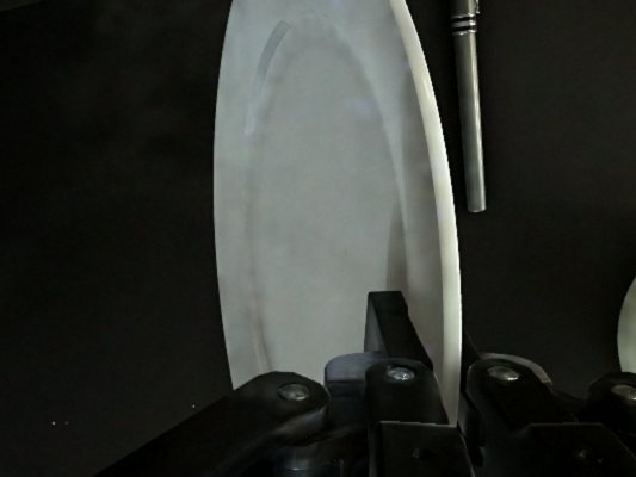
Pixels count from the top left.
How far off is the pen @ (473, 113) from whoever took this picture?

Around 35.2cm

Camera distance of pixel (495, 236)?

Around 37.6cm

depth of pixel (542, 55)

Around 36.3cm

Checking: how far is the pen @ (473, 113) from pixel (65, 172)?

Around 19.1cm

